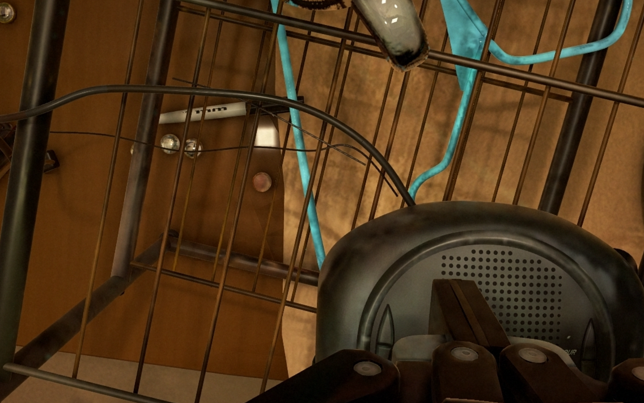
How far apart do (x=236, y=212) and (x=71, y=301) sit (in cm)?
41.4

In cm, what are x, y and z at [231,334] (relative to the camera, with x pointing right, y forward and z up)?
(-8.7, 65.5, -12.7)

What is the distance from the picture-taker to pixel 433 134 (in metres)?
0.606

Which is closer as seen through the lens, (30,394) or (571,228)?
(571,228)

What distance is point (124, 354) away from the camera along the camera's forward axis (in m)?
0.664

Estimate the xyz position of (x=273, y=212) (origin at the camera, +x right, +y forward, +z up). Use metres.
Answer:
(-0.045, 0.632, -0.010)

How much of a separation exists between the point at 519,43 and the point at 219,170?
288mm

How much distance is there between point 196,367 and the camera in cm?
66.2

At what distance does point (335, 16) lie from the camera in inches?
23.30

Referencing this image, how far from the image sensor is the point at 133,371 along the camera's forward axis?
1.494 meters

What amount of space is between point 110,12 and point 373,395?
56.9 cm

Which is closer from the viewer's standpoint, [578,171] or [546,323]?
[546,323]

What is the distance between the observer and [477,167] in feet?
2.000

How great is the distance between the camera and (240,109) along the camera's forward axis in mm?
604

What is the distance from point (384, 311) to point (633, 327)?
97 millimetres

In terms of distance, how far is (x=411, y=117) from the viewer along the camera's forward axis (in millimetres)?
604

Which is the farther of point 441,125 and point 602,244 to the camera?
point 441,125
